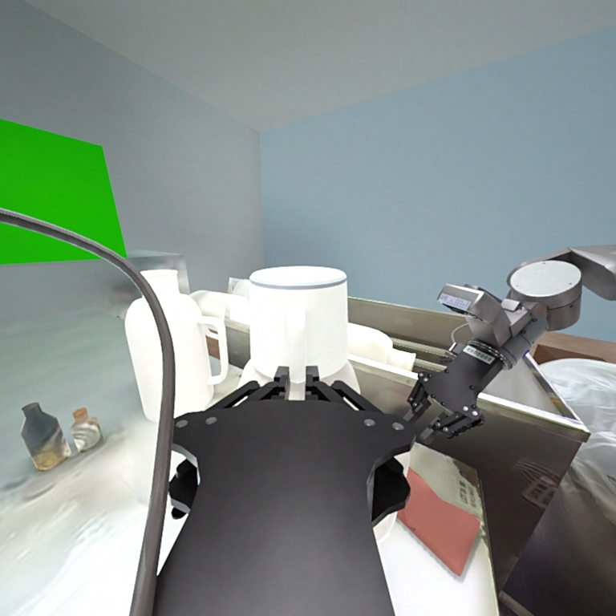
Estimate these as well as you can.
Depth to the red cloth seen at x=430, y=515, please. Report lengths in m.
About 0.28 m
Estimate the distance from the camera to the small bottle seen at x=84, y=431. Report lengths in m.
About 0.35 m
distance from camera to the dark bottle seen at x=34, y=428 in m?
About 0.31 m
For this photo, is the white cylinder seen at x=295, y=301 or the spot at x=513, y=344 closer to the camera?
The white cylinder seen at x=295, y=301
